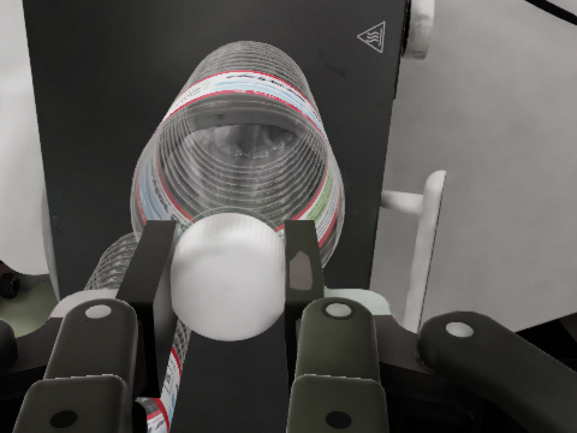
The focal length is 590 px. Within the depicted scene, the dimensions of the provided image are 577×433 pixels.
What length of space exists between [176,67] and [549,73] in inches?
14.50

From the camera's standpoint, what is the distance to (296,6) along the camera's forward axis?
0.307 m

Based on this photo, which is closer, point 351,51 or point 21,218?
point 351,51

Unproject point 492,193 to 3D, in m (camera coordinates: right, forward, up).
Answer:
(0.197, 0.581, 0.023)

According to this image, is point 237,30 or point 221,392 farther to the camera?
point 221,392

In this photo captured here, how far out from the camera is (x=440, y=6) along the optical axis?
1.664ft

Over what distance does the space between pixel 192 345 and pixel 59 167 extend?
0.145 m

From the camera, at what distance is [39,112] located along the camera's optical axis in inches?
12.73

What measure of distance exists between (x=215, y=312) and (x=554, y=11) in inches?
17.35

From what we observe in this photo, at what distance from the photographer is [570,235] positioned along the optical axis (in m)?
0.603

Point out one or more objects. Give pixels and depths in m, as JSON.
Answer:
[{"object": "black power cord", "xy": [560, 11], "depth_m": 0.464}]

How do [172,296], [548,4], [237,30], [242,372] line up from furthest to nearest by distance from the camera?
[548,4], [242,372], [237,30], [172,296]

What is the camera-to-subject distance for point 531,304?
63.6 centimetres

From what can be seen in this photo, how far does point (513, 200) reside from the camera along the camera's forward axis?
23.02 inches

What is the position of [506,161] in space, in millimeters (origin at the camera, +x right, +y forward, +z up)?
(206, 568, 52)

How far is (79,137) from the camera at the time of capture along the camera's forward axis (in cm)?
33.0

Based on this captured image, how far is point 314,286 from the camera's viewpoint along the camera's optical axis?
0.359 ft

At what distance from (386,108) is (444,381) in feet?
0.841
